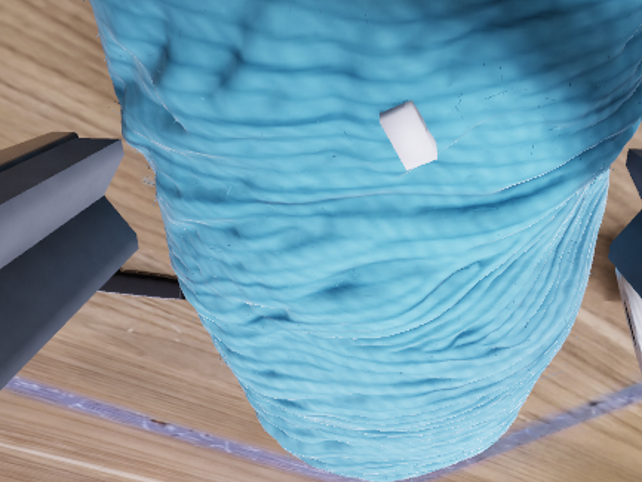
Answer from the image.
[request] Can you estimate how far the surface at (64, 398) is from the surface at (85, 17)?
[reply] 255 mm
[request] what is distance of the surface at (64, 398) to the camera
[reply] 371 mm
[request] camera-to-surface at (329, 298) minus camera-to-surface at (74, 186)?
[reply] 23 mm
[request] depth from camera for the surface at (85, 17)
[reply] 186 mm
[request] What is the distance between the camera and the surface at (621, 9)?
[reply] 74 mm
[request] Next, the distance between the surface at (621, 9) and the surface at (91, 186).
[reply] 78 mm
